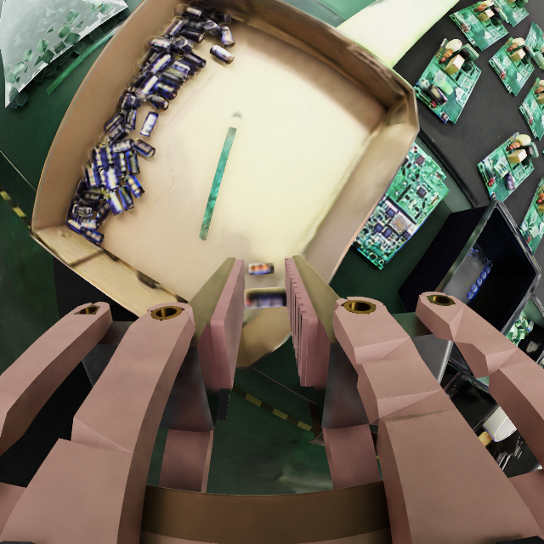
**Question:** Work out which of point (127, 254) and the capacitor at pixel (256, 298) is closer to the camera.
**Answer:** the capacitor at pixel (256, 298)

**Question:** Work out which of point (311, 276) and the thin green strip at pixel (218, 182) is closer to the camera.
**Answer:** point (311, 276)

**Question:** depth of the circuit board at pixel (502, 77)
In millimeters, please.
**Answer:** around 138mm

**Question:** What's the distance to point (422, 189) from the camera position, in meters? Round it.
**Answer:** around 0.16m

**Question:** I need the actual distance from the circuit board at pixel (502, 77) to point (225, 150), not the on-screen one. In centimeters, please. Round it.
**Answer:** around 28cm

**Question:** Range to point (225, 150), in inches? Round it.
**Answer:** around 7in

